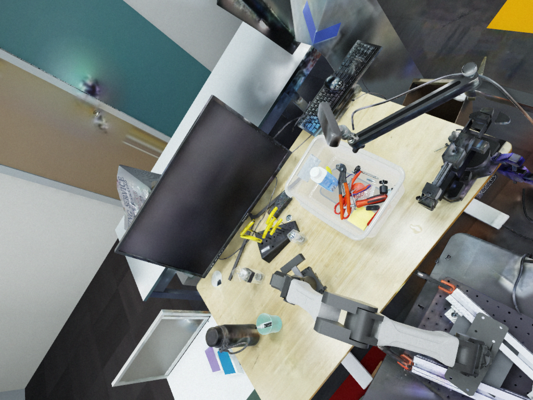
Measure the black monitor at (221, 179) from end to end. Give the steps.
Physical size ≈ 71.8 cm
Edges: (166, 267), (255, 125)
Size in pixels = sqrt((255 - 166)^2 + (267 - 125)^2) = 168 px
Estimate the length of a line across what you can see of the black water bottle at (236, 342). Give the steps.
Physical size ≈ 10.7 cm
Edges: (236, 324), (237, 353)
Size in pixels = sqrt((237 - 236)^2 + (353 - 324)^2) = 29 px
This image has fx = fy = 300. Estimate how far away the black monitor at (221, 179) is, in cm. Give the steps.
Depth = focal length * physical size / size in pixels = 300 * 71.8 / 168 = 128.2 cm
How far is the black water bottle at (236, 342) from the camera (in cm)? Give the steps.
Depth = focal length * physical size / size in pixels = 300 * 10.7 / 29 = 110.7 cm
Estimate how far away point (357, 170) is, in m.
1.152
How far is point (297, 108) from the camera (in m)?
2.604
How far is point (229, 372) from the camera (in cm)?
136.1
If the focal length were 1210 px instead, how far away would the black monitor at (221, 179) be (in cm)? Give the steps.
Depth = focal length * physical size / size in pixels = 1210 * 71.8 / 168 = 517.1 cm
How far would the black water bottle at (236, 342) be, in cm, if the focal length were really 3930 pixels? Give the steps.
Depth = focal length * physical size / size in pixels = 3930 * 10.7 / 29 = 1450.0 cm
